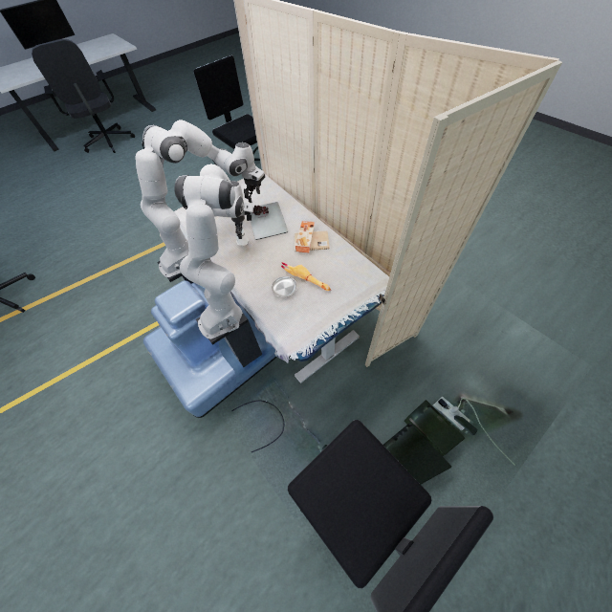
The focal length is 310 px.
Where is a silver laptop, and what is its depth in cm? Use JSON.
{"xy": [277, 225], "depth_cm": 192.1}
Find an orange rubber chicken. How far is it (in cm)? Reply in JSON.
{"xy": [295, 272], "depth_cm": 166.8}
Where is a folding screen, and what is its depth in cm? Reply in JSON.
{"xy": [380, 162], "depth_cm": 148.6}
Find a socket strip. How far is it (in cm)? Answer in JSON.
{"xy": [442, 405], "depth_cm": 199.1}
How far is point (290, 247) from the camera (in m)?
1.833
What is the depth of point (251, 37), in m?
1.607
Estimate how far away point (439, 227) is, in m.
1.228
